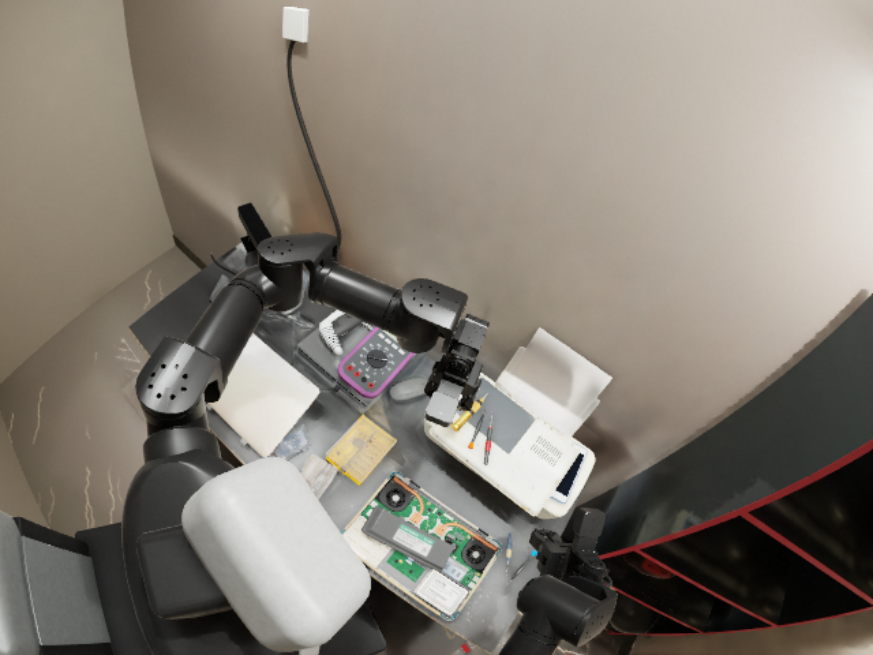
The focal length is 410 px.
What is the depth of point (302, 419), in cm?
103.2
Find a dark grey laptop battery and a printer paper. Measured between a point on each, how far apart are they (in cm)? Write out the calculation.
Dark grey laptop battery: pixel (385, 524), depth ≈ 87.7 cm
Printer paper: pixel (542, 386), depth ≈ 99.0 cm
Offset across the image ≈ 49.1 cm
Depth offset = 99.0 − 87.7 = 11.3 cm
Distance = √(offset across the image² + depth offset²) = √(49.1² + 11.3²) = 50.4 cm
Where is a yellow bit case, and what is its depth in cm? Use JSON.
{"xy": [366, 441], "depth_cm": 100.2}
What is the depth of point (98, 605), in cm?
27.1
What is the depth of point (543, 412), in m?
1.015
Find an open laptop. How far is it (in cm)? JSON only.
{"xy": [398, 491], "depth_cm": 95.0}
